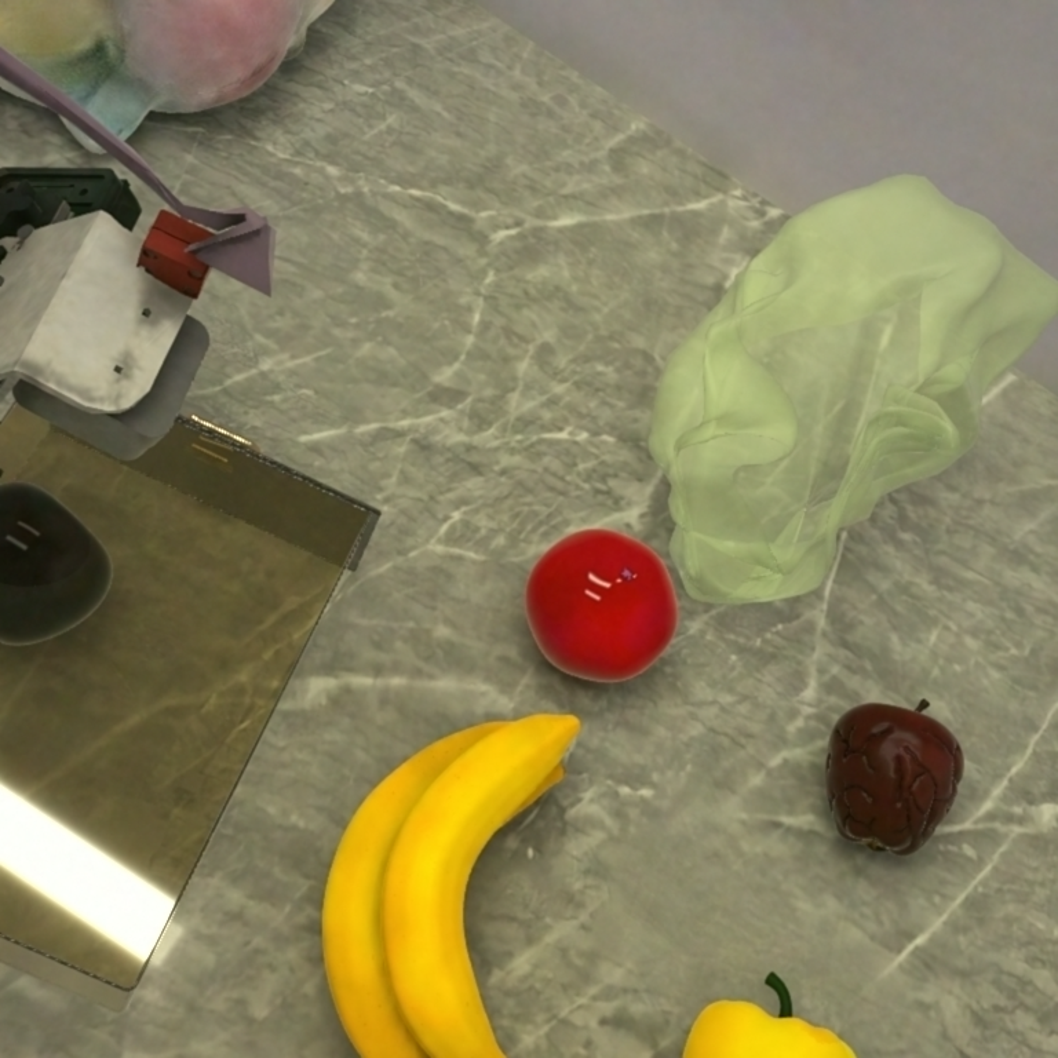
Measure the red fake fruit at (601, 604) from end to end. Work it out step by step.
Actual span ≈ 7.1 cm
Edge pixels: (601, 529), (601, 681)
Span in pixels = 681 − 529 = 152 px
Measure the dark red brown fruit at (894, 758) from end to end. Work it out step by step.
Actual span ≈ 7.1 cm
Edge pixels: (894, 705), (894, 855)
Span in pixels = 855 − 705 = 150 px
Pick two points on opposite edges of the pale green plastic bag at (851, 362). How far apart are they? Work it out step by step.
Actual span ≈ 22.7 cm
Edge pixels: (670, 553), (987, 220)
Span in pixels = √((987 − 670)² + (553 − 220)²) = 460 px
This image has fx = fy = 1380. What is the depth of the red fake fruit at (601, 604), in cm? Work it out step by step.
Depth = focal length × actual span ÷ span in pixels = 1380 × 7.1 ÷ 152 = 64.5 cm
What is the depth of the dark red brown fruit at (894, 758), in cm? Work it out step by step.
Depth = focal length × actual span ÷ span in pixels = 1380 × 7.1 ÷ 150 = 65.3 cm
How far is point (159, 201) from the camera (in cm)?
73.0
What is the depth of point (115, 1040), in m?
0.541
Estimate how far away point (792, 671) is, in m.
0.714
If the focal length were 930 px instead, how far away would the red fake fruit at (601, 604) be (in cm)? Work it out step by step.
Depth = focal length × actual span ÷ span in pixels = 930 × 7.1 ÷ 152 = 43.4 cm
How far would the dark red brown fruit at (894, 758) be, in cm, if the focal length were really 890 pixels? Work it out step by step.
Depth = focal length × actual span ÷ span in pixels = 890 × 7.1 ÷ 150 = 42.1 cm
